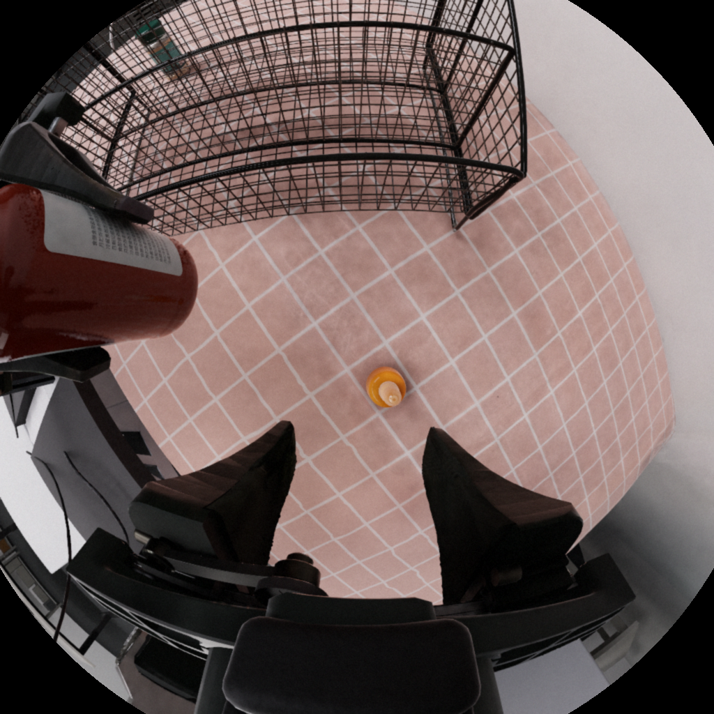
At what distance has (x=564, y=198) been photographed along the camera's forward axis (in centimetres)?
22.5

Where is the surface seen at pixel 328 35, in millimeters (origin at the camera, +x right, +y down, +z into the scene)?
(-36, -411, 196)

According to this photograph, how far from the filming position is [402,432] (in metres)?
0.25

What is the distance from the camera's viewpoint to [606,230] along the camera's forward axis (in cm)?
22.8

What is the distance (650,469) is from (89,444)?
98.7cm

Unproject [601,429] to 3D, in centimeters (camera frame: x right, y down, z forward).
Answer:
(30.3, 8.9, 25.5)

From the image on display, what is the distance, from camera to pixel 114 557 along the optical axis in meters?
0.04

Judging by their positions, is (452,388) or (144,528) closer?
(144,528)

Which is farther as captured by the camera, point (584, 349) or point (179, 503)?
point (584, 349)

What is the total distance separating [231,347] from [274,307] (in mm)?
53

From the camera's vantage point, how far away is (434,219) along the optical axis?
0.23 m

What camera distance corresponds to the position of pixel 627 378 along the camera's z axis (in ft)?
0.82

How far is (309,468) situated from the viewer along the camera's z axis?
251 millimetres

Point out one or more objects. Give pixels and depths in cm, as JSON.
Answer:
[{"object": "black wire rack", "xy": [456, 145], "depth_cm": 17.5}]

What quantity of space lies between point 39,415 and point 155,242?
1.441 feet

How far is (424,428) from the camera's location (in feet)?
0.81

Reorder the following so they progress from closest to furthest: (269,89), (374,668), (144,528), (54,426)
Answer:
1. (374,668)
2. (144,528)
3. (269,89)
4. (54,426)

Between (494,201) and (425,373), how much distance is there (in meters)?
0.15
